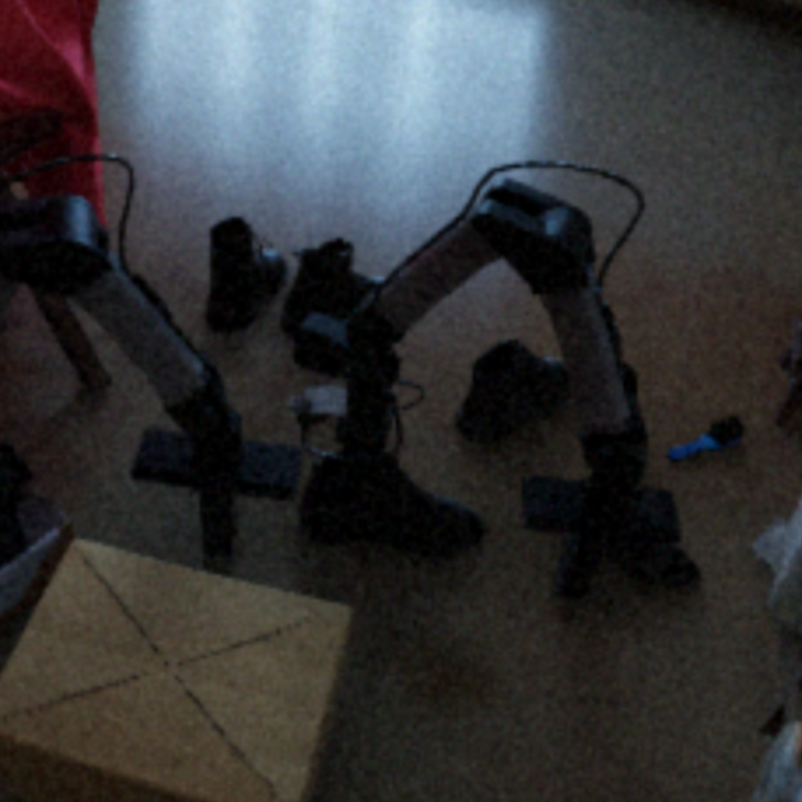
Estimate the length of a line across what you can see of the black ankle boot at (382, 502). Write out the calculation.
Actual size ≈ 25.8 cm
Edge pixels: (302, 493), (476, 513)
Apparent size = √((476 - 302)² + (513 - 493)²) = 175 px
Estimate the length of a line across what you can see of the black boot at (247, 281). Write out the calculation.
Actual size ≈ 18.1 cm
Edge pixels: (243, 328), (252, 229)
Apparent size = √((252 - 243)² + (328 - 229)²) = 99 px
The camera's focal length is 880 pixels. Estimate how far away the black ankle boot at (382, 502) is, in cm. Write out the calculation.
Depth = focal length × actual size / apparent size = 880 × 25.8 / 175 = 129.7 cm
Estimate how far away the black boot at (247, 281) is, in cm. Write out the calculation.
Depth = focal length × actual size / apparent size = 880 × 18.1 / 99 = 160.9 cm
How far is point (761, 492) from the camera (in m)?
1.357
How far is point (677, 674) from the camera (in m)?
1.089
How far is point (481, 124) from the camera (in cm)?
237.9
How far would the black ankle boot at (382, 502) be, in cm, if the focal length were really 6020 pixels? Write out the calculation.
Depth = focal length × actual size / apparent size = 6020 × 25.8 / 175 = 887.5 cm
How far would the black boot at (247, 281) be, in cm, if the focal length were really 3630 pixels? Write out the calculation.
Depth = focal length × actual size / apparent size = 3630 × 18.1 / 99 = 663.7 cm
